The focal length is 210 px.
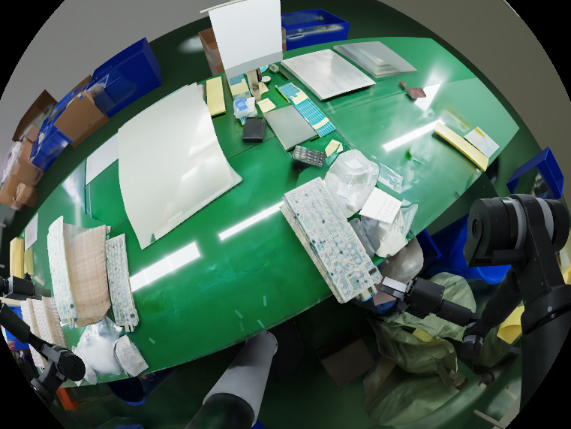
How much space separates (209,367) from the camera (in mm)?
1167

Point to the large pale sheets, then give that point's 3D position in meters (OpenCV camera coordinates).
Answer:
(178, 152), at (-0.401, -0.233, 0.698)

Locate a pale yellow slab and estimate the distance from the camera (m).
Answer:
(457, 139), 0.766 m

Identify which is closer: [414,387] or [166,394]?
[414,387]

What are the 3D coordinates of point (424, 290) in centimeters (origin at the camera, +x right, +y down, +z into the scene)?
(30.8, 16.8, 37.9)

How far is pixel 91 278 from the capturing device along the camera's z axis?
20.79 inches

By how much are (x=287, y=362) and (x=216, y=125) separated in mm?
1421

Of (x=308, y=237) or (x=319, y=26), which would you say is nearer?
(x=308, y=237)

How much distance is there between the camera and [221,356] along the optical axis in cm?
119.6

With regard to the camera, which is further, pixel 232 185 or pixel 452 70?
pixel 452 70

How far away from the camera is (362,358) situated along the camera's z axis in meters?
0.99

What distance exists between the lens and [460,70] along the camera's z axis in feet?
3.32

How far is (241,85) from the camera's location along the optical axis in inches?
34.47

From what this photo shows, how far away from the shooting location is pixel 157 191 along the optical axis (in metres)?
0.67

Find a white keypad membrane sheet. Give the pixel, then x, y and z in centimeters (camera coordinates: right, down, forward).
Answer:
(321, 227), at (9.9, 3.5, 57.3)

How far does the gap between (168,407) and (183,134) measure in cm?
200.0

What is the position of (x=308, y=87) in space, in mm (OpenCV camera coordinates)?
(106, -598, 872)

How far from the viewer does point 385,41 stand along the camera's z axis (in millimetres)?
1060

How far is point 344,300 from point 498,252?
1.372 feet

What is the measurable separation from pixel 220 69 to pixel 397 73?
116.9cm
